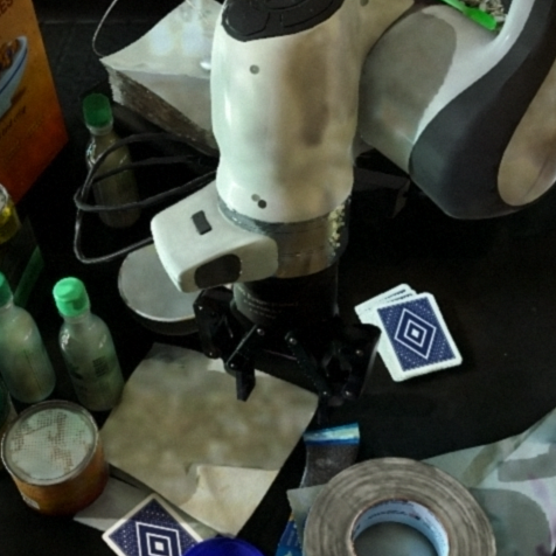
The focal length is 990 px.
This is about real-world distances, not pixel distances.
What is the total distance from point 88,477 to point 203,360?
7.12 inches

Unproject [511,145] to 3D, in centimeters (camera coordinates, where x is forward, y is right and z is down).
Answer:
(54.8, 12.6, -7.1)

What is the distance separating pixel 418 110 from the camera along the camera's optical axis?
57.1 centimetres

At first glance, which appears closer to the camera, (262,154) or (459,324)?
(262,154)

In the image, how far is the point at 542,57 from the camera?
53.7 cm

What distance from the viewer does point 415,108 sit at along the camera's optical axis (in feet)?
1.880

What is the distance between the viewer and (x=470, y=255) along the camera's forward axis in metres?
1.051

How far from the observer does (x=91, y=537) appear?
0.856 meters

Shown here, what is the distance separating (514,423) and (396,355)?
126mm

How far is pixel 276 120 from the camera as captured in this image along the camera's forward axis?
56.4cm

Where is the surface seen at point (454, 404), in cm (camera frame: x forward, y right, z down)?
(93.4, 16.7, 12.0)

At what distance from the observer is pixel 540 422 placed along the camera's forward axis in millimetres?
906

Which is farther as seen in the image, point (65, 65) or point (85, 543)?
point (65, 65)

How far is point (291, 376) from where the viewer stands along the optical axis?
0.960 metres

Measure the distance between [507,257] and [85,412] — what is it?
0.469 meters

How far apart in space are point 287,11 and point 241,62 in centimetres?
3.7

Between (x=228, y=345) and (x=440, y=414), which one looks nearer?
(x=228, y=345)
